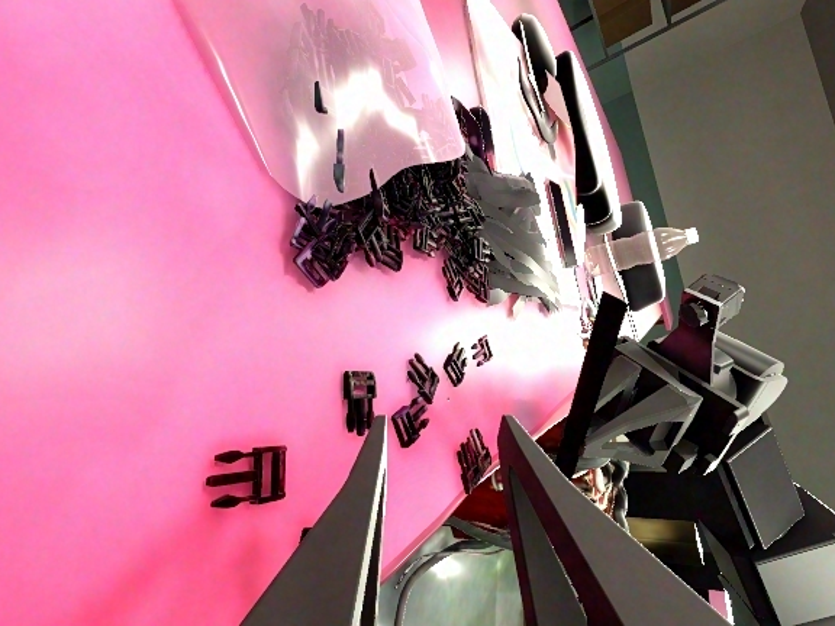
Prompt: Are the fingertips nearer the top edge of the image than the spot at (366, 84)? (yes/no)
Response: No.

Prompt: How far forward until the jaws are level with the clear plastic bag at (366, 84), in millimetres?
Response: Looks like 174 mm.

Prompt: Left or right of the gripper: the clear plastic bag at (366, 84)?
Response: It's left for the clear plastic bag at (366, 84).

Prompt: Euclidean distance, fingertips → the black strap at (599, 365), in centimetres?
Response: approx 15.5 cm

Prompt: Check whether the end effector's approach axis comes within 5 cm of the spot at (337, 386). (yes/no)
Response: No.

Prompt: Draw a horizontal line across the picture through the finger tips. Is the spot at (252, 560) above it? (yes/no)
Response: No.

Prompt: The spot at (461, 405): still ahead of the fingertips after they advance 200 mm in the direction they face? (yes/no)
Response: No.

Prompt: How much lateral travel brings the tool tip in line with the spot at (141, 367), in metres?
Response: Roughly 0.108 m left for the spot at (141, 367).

